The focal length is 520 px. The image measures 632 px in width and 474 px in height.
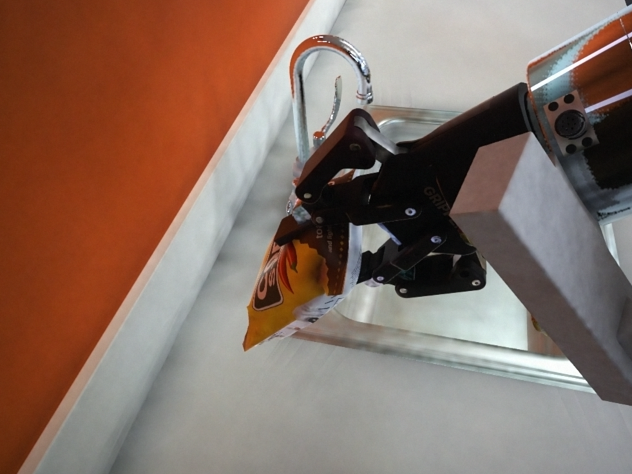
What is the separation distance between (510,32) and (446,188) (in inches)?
37.28

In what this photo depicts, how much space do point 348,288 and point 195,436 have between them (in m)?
0.29

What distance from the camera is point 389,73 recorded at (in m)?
0.97

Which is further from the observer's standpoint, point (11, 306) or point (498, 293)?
point (498, 293)

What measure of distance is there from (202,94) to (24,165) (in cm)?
28.1

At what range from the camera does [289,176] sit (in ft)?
2.56

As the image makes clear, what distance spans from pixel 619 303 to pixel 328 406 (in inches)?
14.25

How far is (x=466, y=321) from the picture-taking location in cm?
71.3

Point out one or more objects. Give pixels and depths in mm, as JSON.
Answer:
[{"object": "chip bag", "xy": [292, 303], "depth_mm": 323}, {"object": "faucet spout", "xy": [330, 40], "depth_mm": 561}, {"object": "faucet handle", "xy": [316, 138], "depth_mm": 730}]

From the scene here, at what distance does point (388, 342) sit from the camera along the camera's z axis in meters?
0.57

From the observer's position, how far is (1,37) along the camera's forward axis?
33.0cm

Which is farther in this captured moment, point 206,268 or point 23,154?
point 206,268

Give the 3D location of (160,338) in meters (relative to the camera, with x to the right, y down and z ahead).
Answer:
(-0.168, 0.109, 0.558)

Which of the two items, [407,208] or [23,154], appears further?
[23,154]

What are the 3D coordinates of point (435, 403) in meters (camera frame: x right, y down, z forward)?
(0.119, 0.167, 0.519)

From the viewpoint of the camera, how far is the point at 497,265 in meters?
0.19

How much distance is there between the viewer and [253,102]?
0.74 metres

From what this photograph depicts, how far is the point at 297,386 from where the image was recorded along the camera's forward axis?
1.780 feet
